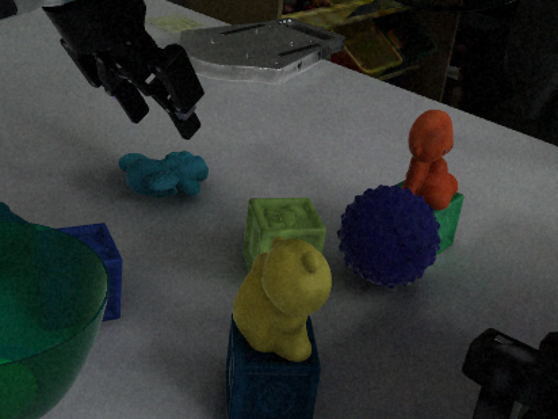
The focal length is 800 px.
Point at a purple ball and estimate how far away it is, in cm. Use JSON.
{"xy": [383, 228], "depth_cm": 63.2}
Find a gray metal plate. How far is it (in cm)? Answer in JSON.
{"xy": [297, 52], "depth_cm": 116.0}
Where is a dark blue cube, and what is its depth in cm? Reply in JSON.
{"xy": [268, 384], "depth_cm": 49.4}
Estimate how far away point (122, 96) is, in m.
0.750
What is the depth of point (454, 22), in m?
2.354
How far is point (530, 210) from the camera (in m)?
0.837
